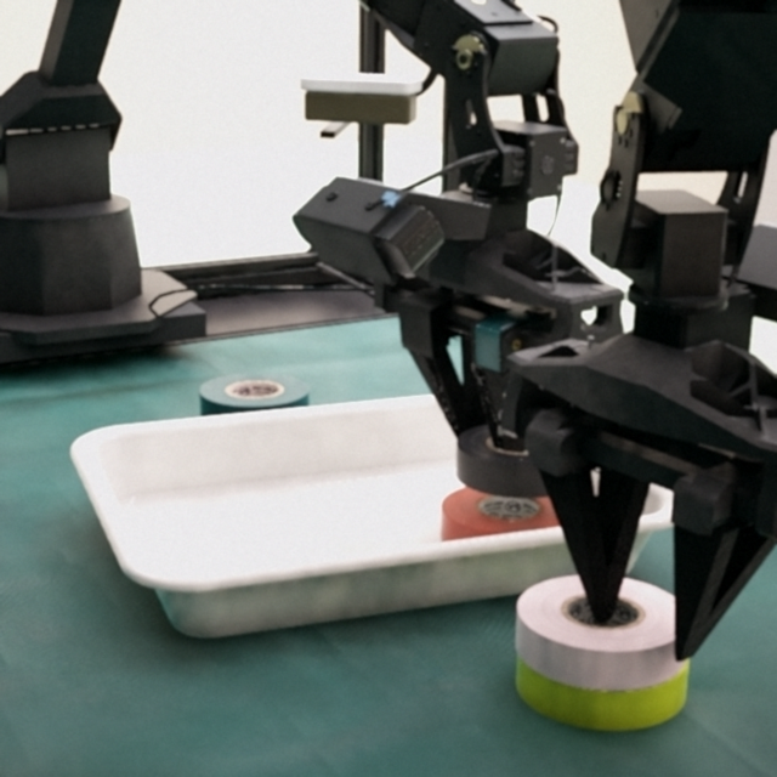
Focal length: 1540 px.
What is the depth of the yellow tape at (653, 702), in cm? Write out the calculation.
Physical size ≈ 7.4 cm
Edges: (517, 690), (685, 696)
Size in pixels = √((685 − 517)² + (696 − 690)²) = 168 px
Distance = focal length × physical size / size in pixels = 1540 × 7.4 / 168 = 67.8 cm
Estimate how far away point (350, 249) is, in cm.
73.5
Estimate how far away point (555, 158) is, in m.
0.777
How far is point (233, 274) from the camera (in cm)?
138.4
